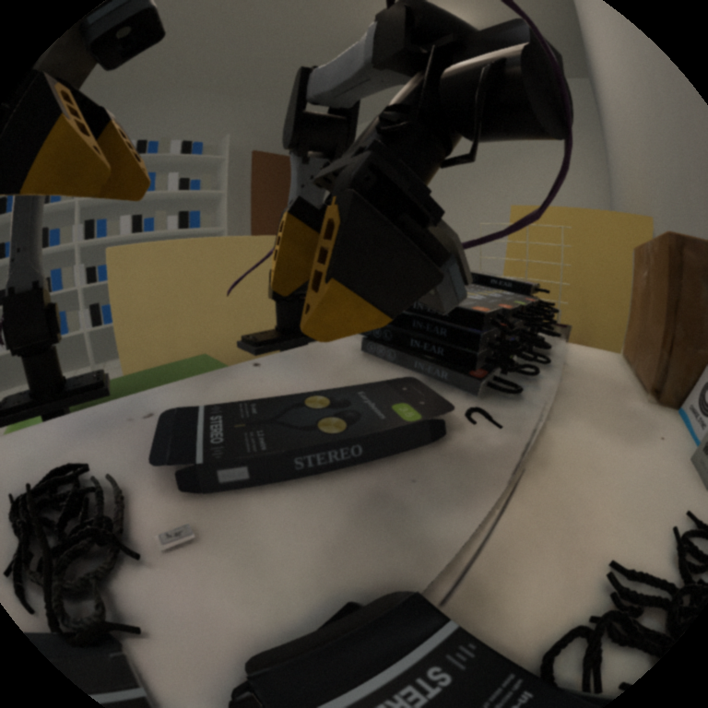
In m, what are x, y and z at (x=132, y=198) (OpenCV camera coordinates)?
(-0.141, -0.099, 0.134)

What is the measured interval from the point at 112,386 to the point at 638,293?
1.321 meters

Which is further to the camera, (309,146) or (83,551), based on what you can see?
(309,146)

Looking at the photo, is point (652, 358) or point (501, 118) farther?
point (652, 358)

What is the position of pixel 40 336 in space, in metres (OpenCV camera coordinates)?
(-0.401, -0.023, 0.228)

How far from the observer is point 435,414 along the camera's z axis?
0.731 ft

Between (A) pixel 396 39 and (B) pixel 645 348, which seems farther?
(B) pixel 645 348

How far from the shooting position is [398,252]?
0.119 metres

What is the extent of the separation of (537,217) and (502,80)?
0.113 metres

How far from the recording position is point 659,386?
0.794 ft

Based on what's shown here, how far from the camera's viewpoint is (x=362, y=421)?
0.210m

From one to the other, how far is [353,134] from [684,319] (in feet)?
1.672

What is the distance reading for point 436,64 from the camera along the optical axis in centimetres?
13.1

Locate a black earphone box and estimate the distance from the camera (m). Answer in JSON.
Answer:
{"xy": [329, 438], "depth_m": 0.190}

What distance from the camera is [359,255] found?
11.3cm

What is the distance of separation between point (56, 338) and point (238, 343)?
1.082 ft

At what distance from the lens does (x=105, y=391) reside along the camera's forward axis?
312mm

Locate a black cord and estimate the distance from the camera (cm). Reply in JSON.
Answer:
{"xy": [64, 516], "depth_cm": 9.3}

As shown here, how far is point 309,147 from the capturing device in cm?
34.1
